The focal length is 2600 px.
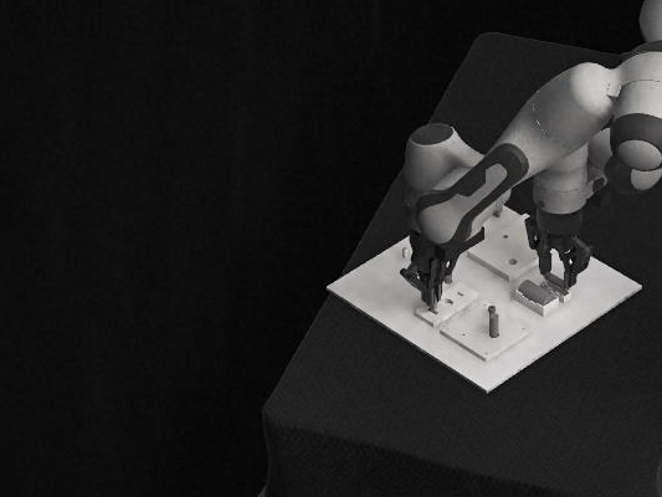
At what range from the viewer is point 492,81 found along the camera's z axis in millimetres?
4971

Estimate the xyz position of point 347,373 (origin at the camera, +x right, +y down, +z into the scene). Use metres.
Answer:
(0.027, 0.207, 4.311)

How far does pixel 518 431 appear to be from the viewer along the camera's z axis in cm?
418.7

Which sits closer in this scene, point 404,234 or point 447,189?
point 447,189

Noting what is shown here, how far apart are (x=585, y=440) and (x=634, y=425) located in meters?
0.087

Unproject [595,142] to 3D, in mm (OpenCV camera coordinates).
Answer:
(432, -174, 4245)

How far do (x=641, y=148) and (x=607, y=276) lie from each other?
2.243ft

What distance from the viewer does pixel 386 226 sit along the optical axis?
462.1 cm

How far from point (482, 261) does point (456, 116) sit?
0.463 metres

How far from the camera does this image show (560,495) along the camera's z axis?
408.4cm

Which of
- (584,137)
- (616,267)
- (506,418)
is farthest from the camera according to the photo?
(616,267)

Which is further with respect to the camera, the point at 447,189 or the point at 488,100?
the point at 488,100

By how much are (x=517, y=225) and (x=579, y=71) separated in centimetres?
71.7

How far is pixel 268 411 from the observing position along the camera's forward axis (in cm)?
424.0

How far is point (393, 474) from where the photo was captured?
13.785 ft

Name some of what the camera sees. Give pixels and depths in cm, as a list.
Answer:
- thick grey cylinder [538, 295]: 440.2 cm

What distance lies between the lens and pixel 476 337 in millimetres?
4352

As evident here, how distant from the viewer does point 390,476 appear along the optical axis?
420.8 centimetres
